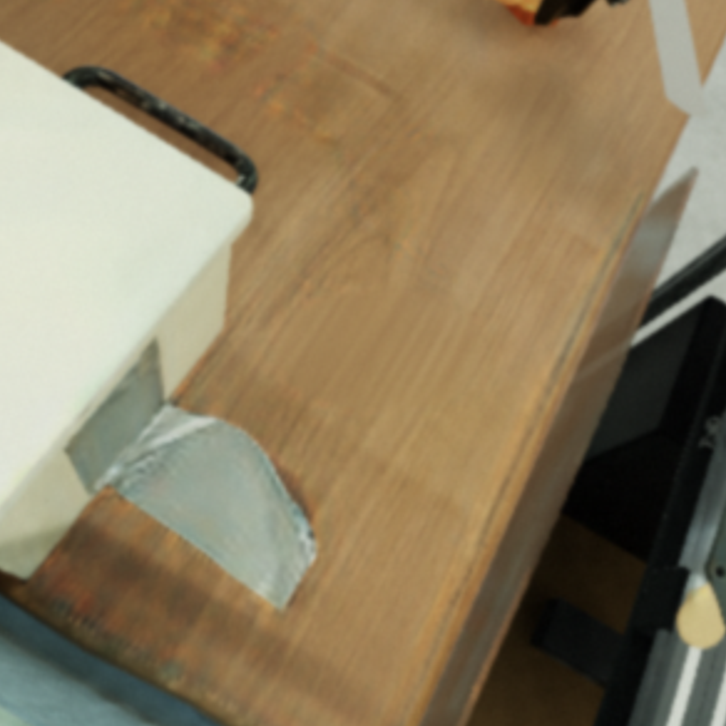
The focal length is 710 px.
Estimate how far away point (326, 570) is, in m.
0.31
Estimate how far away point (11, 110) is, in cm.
24.1
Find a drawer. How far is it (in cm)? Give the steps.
Pixel: (207, 137)
Opposite edges: (76, 67), (258, 179)
Span in the image = √((258 − 76)² + (179 − 67)²) = 214 px
True span ≈ 9.6 cm
Distance from the camera = focal length × true span / span in the image = 710 × 9.6 / 214 = 31.9 cm
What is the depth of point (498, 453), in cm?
34.7
